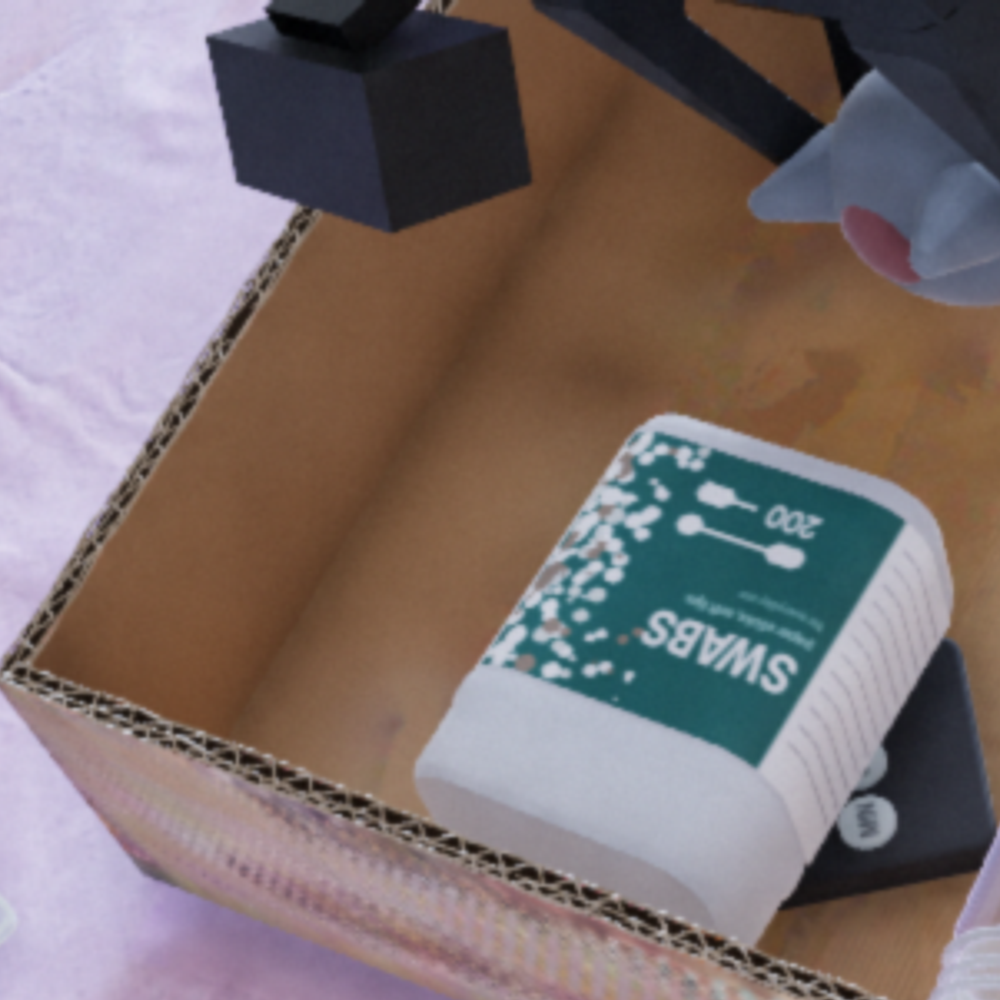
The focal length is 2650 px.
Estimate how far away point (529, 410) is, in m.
0.542
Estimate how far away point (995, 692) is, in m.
0.482
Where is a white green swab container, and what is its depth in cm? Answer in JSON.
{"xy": [672, 553], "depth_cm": 45.2}
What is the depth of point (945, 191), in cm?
42.7
